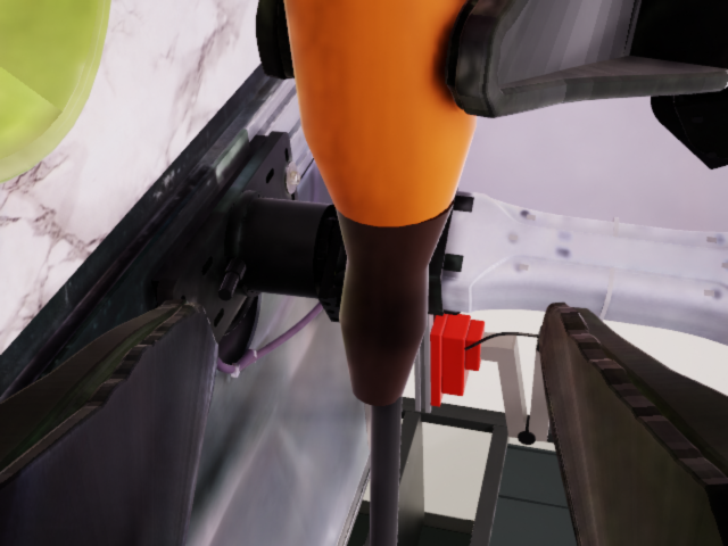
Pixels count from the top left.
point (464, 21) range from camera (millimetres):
112
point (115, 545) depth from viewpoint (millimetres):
107
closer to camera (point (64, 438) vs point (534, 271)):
point (64, 438)
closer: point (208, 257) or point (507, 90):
point (507, 90)
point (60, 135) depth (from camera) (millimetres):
270
